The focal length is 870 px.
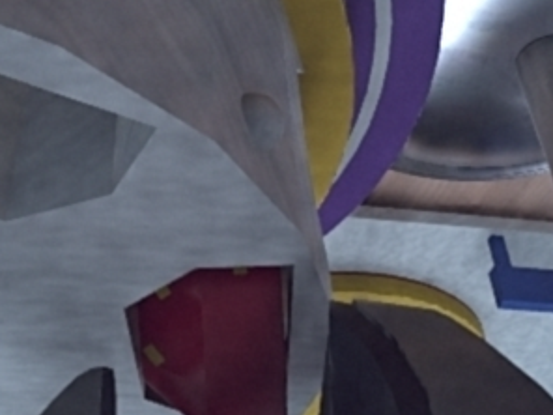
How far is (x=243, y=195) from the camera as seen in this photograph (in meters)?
0.092

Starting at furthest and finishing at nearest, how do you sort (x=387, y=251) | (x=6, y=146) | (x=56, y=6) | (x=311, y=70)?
(x=387, y=251) > (x=311, y=70) > (x=6, y=146) > (x=56, y=6)

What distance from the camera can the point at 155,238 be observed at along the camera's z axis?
0.097 meters

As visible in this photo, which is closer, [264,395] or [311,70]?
[264,395]

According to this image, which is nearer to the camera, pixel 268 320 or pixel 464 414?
pixel 464 414

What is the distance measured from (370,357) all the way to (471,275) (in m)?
0.275

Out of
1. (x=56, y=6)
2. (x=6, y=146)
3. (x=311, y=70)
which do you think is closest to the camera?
(x=56, y=6)

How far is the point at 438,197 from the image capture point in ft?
1.070

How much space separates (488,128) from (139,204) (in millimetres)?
198

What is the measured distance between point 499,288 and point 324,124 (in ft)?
0.601

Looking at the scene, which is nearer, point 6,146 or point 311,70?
point 6,146

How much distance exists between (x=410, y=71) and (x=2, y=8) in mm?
98

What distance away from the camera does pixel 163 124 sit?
0.083m

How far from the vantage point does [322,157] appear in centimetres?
15.5

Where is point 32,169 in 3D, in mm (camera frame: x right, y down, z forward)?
(-28, -4, 97)

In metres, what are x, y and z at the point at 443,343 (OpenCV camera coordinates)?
(0.016, 0.013, 0.085)

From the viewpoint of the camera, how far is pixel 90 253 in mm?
99

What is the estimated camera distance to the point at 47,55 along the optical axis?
75mm

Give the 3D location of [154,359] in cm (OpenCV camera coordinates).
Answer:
(-1.6, 2.0, 11.5)

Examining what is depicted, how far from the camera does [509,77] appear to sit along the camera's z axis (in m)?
0.253

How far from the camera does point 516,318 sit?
378mm

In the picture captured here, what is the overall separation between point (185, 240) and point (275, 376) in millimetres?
23
